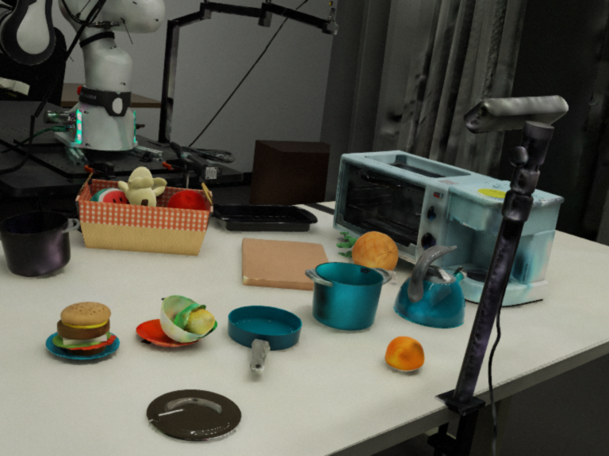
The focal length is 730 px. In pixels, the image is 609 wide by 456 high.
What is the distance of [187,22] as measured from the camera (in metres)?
2.052

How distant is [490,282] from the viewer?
934mm

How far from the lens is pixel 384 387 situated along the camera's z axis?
101.6 centimetres

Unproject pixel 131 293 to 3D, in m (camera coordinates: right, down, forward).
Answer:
(-0.292, 0.110, 1.229)

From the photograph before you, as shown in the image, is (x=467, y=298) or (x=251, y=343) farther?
(x=467, y=298)

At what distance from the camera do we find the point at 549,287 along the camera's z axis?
5.068 ft

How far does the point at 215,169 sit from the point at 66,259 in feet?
1.877

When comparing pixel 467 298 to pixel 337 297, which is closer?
pixel 337 297

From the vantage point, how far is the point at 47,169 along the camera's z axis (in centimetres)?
166.7

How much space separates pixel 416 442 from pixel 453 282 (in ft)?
4.035

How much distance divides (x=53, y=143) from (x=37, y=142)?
0.037 metres

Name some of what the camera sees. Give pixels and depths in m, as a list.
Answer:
- brown cutting board (277, 258): 1.455 m
- black rectangular pan (235, 218): 1.760 m
- teal pot (345, 309): 1.170 m
- toy hamburger (78, 332): 0.962 m
- black saucepan (21, 237): 1.204 m
- teal frying pan (243, 322): 1.163 m

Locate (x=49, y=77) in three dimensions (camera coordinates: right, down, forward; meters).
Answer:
(-1.109, -0.653, 3.162)

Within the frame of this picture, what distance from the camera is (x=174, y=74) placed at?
6.859 ft

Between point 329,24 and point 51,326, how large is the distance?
115.0 cm

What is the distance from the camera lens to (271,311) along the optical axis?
1176 mm

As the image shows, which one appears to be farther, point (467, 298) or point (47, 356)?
point (467, 298)

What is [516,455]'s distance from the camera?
7.684ft
